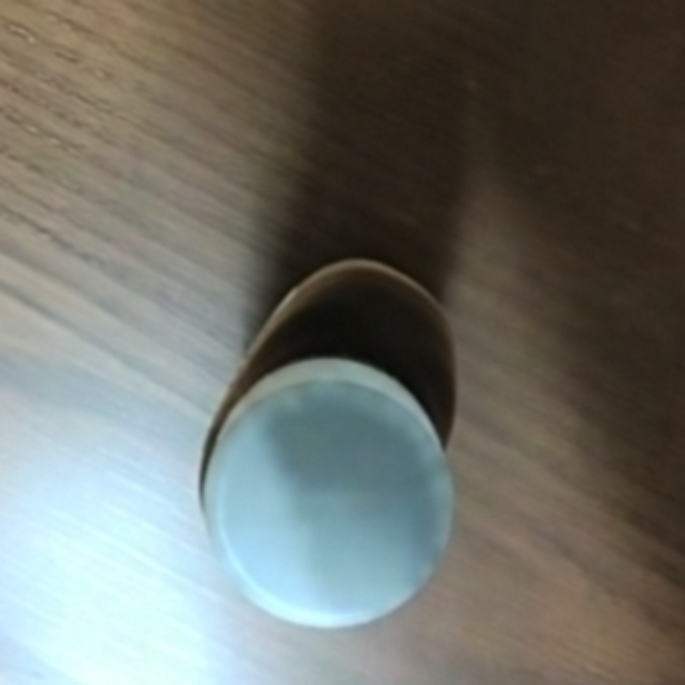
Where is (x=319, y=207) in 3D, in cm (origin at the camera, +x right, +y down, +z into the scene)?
(-0.5, -2.9, 23.5)

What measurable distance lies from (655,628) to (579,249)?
0.08 metres

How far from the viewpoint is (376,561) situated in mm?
128

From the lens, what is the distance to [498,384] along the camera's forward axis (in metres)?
0.24

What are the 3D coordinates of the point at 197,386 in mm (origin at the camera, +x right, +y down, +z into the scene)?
(-31, 9, 239)

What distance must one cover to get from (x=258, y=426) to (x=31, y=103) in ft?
0.44

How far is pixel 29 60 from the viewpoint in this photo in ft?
0.76

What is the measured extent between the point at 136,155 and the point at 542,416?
0.338 ft

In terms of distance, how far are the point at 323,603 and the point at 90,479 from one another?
4.86 inches

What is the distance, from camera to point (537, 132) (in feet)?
0.77

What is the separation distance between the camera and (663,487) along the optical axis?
242mm

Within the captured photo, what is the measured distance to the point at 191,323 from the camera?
0.24m

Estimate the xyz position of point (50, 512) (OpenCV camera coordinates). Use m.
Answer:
(-0.063, 0.036, 0.241)

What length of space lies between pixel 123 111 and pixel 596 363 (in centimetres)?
11.4

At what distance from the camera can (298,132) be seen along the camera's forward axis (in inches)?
9.20

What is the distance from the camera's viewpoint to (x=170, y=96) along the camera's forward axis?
0.23m

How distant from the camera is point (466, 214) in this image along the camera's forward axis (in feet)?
0.77

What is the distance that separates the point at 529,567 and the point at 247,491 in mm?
130
